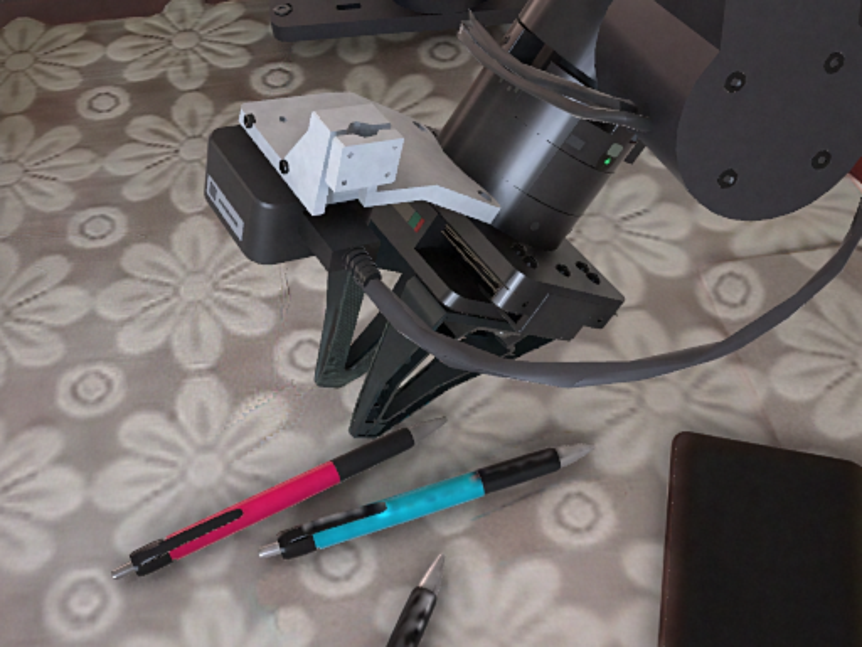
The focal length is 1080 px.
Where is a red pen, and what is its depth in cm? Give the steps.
Location: (288, 489)
Opposite edges: (112, 576), (336, 468)
Apparent span = √((336 - 112)² + (576 - 468)²) = 249 px
True span ≈ 9.4 cm
Distance = focal length × true span / apparent span = 1080 × 9.4 / 249 = 40.8 cm
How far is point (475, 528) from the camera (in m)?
0.42
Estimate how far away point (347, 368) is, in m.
0.42
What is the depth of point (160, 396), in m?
0.47
